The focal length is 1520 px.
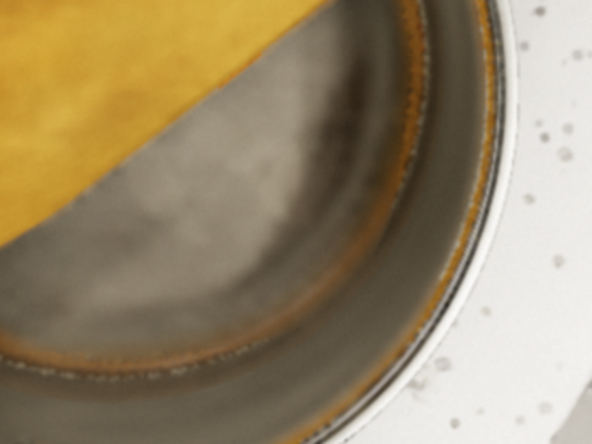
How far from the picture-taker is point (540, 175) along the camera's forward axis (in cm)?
30.0

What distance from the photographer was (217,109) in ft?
0.907

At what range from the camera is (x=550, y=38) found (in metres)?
0.295

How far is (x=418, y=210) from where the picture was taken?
0.261 meters

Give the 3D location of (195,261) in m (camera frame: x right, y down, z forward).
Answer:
(-0.019, 0.007, 0.282)

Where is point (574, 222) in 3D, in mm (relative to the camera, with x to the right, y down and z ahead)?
(55, 0, 301)

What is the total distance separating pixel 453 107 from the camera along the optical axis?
0.821 ft

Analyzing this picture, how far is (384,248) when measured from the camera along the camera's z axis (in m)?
0.272

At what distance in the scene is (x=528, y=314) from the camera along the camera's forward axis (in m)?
0.305

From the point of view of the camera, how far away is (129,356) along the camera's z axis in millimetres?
283

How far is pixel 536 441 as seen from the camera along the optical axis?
31.0 centimetres

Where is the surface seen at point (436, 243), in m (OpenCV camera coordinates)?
(0.022, 0.003, 0.238)
